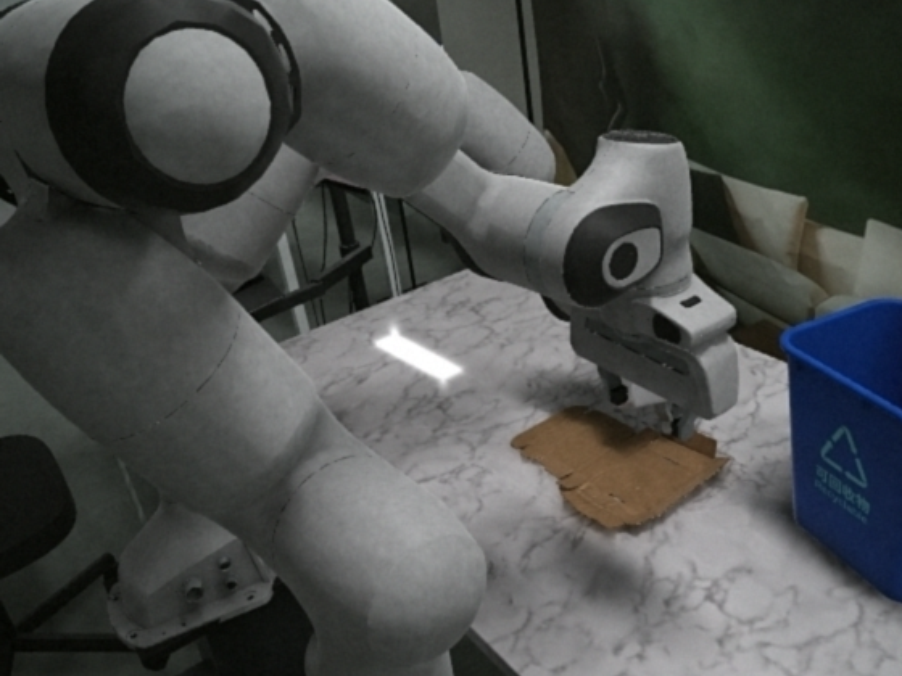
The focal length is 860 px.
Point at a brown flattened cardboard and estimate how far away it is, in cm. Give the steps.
Position in the image: (601, 440)
Endpoints: (520, 450), (697, 487)
Span in pixels = √((697 - 520)² + (487 - 450)²) = 181 px
Real span ≈ 26.2 cm
Depth = focal length · real span / span in pixels = 860 · 26.2 / 181 = 124.5 cm
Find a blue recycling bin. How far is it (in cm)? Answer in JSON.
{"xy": [885, 404], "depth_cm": 82.8}
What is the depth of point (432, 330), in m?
1.63
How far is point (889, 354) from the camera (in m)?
1.04
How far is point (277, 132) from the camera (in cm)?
41.1
